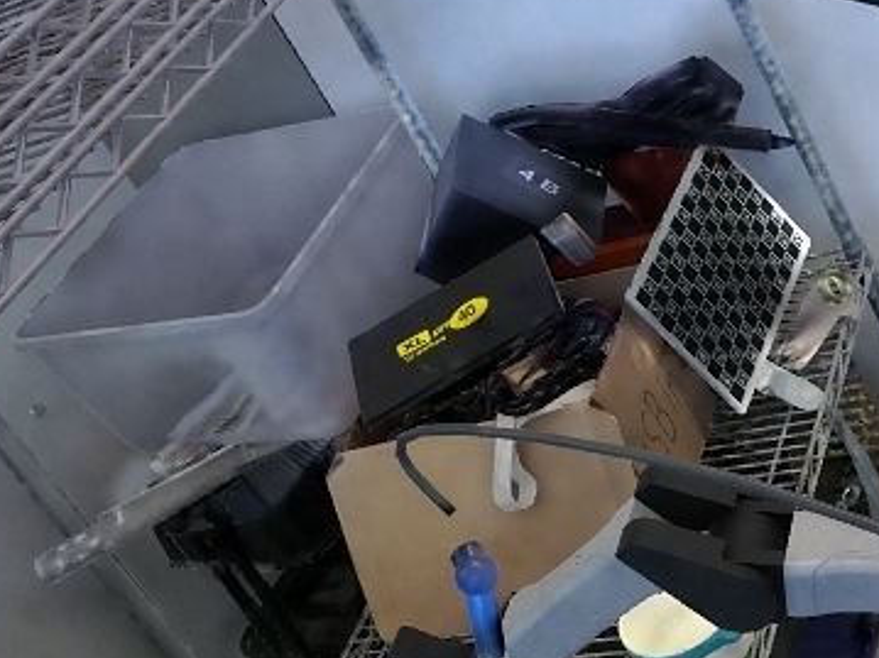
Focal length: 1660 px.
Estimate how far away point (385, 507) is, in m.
1.816
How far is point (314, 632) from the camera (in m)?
2.372
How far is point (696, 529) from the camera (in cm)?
127.5
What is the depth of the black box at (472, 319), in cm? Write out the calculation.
Real span ≈ 25.4 cm
Edge pixels: (355, 388), (550, 274)
Apparent span = √((550 - 355)² + (388 - 274)²) = 226 px
Depth = focal length · real span / apparent span = 1660 · 25.4 / 226 = 186.6 cm
